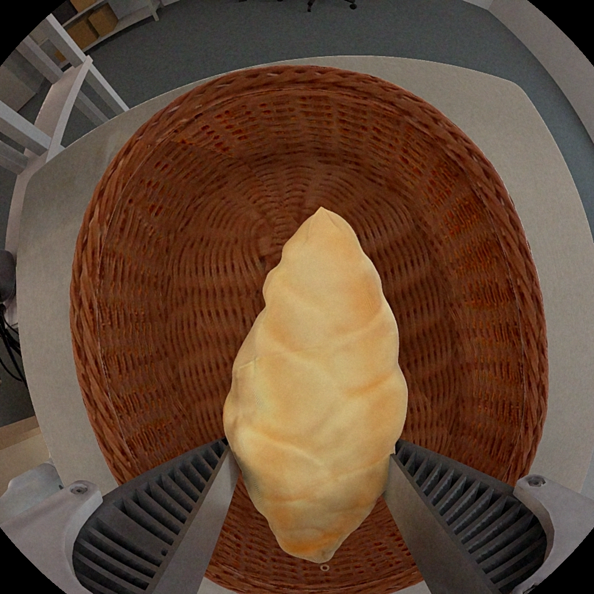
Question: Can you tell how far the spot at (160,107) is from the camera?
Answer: about 174 millimetres

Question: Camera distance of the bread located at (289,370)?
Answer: about 96 millimetres

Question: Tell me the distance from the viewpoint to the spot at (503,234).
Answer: about 98 millimetres

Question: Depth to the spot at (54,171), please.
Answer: about 174 millimetres

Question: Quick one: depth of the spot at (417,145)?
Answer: about 122 millimetres

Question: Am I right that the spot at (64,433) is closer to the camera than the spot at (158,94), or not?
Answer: yep

